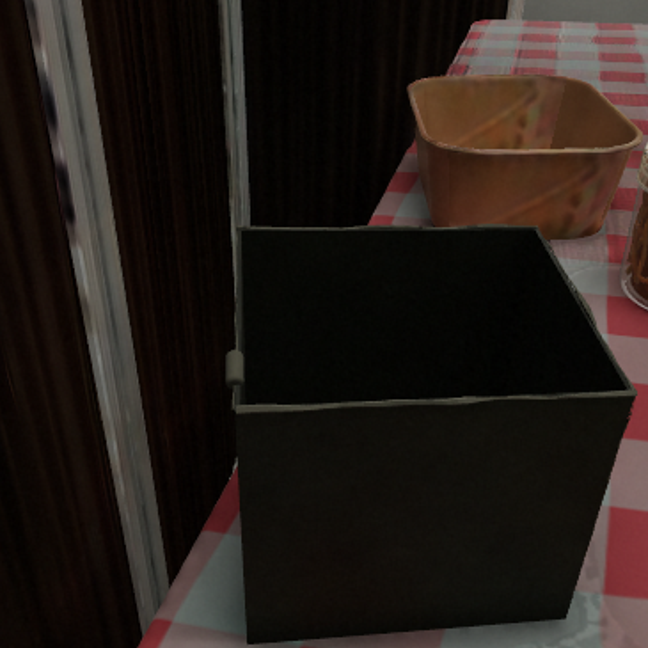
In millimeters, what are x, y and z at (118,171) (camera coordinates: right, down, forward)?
(-170, -123, 690)

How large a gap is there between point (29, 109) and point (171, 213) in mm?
312

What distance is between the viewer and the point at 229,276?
1.160m

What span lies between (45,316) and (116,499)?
0.702 ft

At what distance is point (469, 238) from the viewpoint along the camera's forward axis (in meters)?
0.292

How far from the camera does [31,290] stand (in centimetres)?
56.3

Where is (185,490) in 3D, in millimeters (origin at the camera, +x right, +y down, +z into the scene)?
(-162, 195, 942)

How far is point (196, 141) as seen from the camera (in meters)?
0.938

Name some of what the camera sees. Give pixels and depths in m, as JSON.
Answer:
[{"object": "black open box", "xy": [476, 492], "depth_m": 0.211}, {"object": "brown paper food box", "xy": [535, 169], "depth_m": 0.462}]

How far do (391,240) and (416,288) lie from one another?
2.1 centimetres

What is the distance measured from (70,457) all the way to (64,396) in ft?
0.171

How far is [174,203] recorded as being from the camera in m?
0.860

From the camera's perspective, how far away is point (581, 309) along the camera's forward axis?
0.238m

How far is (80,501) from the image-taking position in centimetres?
65.8

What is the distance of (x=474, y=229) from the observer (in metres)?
0.290
